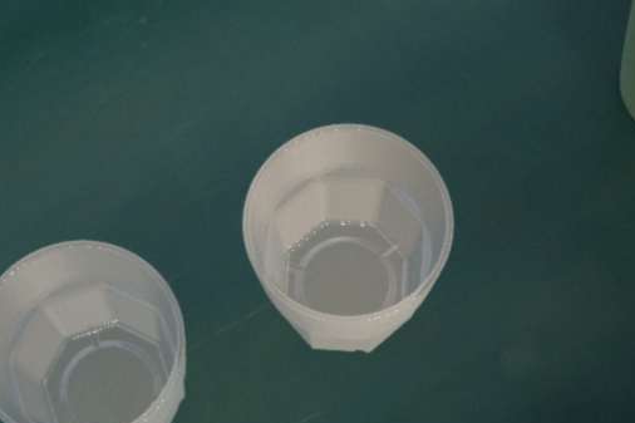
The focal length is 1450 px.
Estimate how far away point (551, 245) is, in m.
0.66
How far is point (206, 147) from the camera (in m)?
0.68
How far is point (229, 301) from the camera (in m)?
0.66
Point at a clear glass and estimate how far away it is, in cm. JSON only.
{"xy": [383, 235], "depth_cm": 65.8}
